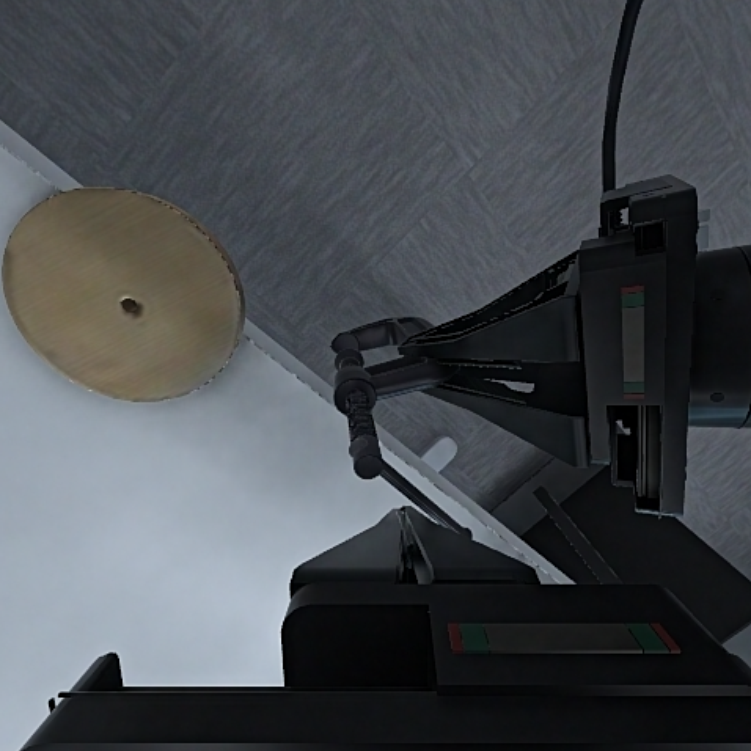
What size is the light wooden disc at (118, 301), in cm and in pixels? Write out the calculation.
Actual size ~ 9.1 cm
Edges: (77, 384), (168, 202)
Size in pixels = sqrt((168 - 77)**2 + (384 - 202)**2) = 203 px
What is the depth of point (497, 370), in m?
0.179
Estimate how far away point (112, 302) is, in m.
0.168
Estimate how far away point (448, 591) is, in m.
0.070
